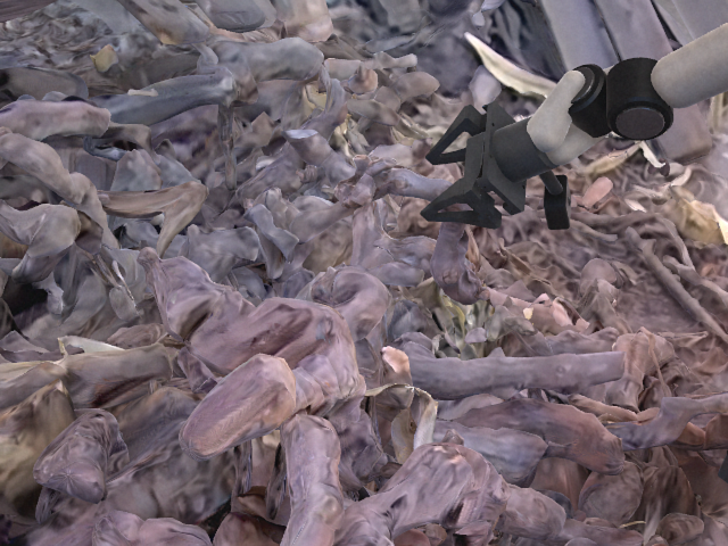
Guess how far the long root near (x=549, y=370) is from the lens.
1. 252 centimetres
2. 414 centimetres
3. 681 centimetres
1
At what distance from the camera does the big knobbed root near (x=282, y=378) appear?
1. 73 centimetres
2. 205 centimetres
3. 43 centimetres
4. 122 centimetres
2
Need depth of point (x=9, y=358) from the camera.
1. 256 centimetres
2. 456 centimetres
1
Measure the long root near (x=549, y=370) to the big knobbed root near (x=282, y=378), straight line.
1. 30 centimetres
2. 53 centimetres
2
